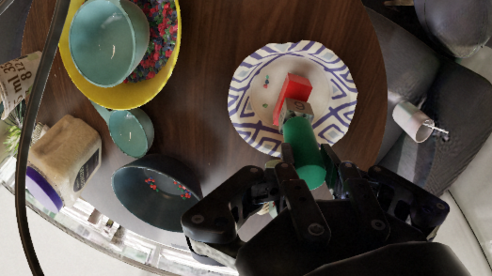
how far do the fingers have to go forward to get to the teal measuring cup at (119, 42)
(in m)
0.054 meters
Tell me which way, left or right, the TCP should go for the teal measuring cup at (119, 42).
left
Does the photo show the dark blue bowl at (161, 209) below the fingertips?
yes
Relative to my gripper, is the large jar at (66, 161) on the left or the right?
left
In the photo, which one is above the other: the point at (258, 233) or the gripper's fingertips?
the gripper's fingertips
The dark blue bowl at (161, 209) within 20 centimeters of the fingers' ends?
no
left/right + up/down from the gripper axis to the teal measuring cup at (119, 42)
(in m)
0.198 meters to the left, 0.109 meters up
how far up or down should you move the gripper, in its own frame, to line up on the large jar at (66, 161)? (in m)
0.038 meters down
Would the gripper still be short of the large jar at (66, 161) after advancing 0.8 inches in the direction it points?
yes
